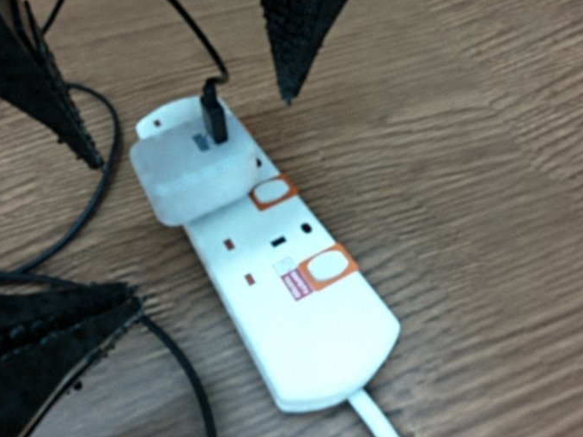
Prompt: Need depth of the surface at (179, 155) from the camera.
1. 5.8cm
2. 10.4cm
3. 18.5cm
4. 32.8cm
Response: 3

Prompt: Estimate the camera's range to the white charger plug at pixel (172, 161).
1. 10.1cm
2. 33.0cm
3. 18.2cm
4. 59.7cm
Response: 3

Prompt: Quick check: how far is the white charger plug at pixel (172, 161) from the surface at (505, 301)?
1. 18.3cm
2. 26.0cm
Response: 1

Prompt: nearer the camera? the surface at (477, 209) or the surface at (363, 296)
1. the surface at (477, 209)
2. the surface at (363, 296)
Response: 2

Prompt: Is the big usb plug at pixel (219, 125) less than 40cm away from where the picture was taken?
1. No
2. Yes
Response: 2

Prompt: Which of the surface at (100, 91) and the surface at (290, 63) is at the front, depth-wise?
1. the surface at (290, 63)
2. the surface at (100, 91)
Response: 1

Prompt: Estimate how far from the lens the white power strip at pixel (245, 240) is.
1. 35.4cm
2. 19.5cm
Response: 2

